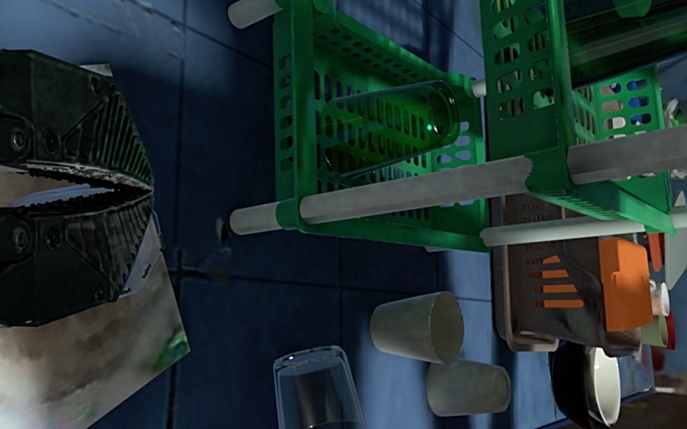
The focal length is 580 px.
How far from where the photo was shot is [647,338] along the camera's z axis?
1505 millimetres

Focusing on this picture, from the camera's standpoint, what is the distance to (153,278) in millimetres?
414

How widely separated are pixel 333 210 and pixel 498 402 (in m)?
0.38

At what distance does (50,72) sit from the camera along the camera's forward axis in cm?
12.9

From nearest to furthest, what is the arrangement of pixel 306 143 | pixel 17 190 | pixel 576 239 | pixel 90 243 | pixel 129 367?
pixel 90 243, pixel 17 190, pixel 129 367, pixel 306 143, pixel 576 239

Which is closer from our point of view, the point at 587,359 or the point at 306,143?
the point at 306,143

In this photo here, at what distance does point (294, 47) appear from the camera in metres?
0.45

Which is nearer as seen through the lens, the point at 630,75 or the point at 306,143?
the point at 306,143

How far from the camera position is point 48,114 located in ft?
0.42

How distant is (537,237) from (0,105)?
606mm

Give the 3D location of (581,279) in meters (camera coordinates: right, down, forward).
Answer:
(0.327, 0.090, 0.794)

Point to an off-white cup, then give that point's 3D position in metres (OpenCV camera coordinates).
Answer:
[400, 330], at (0.058, 0.118, 0.586)

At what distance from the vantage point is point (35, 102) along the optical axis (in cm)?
12.4

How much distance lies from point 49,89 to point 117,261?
0.172 feet

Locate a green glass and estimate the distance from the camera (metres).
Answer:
[406, 113], 0.503 metres

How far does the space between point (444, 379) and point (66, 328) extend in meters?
0.46

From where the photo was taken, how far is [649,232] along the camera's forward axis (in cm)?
58.2

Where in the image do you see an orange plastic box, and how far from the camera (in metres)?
[620, 300], 0.737 metres

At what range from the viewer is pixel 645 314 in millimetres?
739

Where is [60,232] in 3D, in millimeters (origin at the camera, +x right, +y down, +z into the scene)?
(-65, 4, 133)
